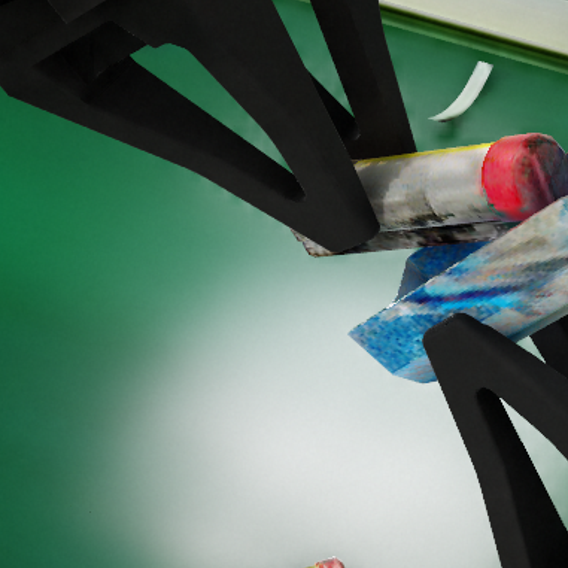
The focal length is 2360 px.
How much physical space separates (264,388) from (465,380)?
53.3 centimetres

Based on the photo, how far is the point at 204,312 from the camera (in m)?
1.04

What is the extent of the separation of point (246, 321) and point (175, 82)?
185 millimetres

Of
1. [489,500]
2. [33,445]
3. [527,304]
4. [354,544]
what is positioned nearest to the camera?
[527,304]

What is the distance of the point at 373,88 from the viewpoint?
1.543ft

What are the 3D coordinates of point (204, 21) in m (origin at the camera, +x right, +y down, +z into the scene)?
(-0.014, -0.048, 0.430)

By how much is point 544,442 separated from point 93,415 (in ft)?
0.64

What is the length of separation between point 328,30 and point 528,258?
2.48 inches

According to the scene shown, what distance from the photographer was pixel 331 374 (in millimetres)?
1004

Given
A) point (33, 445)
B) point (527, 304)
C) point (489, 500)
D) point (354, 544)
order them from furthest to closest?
point (33, 445) → point (354, 544) → point (489, 500) → point (527, 304)

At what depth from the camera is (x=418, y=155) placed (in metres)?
0.47

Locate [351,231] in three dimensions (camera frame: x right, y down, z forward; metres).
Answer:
(0.013, -0.010, 0.472)

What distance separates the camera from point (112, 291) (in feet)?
3.49

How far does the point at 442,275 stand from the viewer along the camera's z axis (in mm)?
463

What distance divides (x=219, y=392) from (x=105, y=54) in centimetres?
55.0

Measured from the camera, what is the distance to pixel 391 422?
0.98 m

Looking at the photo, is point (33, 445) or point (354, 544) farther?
point (33, 445)

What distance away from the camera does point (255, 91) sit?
44.6 cm

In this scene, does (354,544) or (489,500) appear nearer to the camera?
(489,500)

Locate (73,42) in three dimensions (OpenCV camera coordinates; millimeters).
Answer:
(-41, -47, 463)

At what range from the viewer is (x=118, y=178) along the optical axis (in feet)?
3.69

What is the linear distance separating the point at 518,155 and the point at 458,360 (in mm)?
50

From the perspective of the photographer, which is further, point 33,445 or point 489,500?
point 33,445
